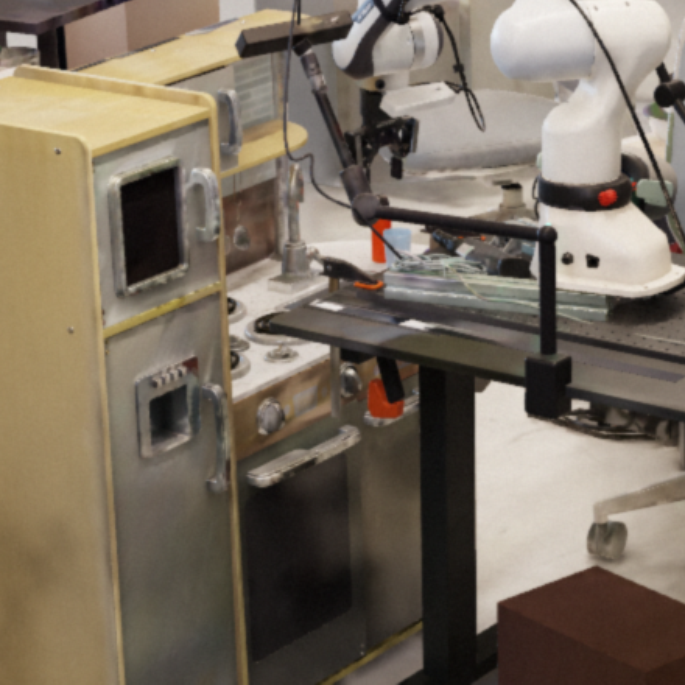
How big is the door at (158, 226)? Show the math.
Physical size ≈ 23.9 cm
Edge pixels: (153, 137), (163, 303)
Apparent size = √((163 − 153)² + (303 − 137)²) = 166 px
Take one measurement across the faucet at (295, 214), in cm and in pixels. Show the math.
Physical size ≈ 12.8 cm
Edge pixels: (295, 163), (295, 242)
Apparent size = 242 − 163 = 79 px
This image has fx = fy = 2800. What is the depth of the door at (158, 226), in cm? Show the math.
Distance = focal length × physical size ÷ apparent size = 2800 × 23.9 ÷ 166 = 403.1 cm
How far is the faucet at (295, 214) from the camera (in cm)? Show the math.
Distance = focal length × physical size ÷ apparent size = 2800 × 12.8 ÷ 79 = 453.7 cm
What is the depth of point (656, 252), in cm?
388.4
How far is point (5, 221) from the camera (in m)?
3.87
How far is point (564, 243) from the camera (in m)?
3.90
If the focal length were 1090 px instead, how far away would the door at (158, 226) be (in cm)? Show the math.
Distance = focal length × physical size ÷ apparent size = 1090 × 23.9 ÷ 166 = 156.9 cm
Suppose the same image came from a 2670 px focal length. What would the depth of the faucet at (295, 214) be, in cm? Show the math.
Distance = focal length × physical size ÷ apparent size = 2670 × 12.8 ÷ 79 = 432.6 cm
